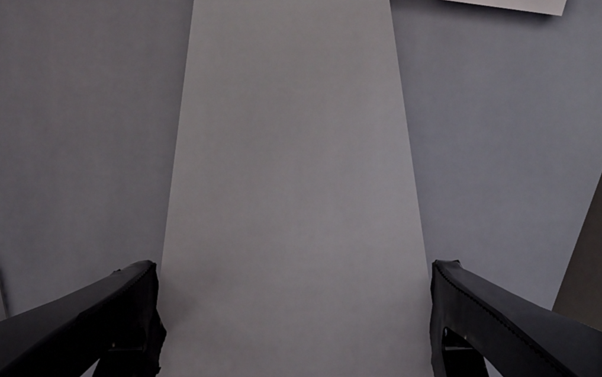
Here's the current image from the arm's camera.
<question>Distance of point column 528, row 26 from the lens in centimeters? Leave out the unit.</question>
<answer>14.0</answer>
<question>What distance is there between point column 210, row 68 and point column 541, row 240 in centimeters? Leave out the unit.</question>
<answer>11.9</answer>
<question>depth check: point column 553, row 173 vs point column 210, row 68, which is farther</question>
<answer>point column 553, row 173</answer>
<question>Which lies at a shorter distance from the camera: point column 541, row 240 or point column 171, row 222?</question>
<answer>point column 171, row 222</answer>
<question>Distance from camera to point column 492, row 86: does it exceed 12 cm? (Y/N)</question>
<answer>Y</answer>
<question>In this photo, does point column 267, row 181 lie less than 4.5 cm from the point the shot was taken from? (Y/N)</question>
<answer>N</answer>
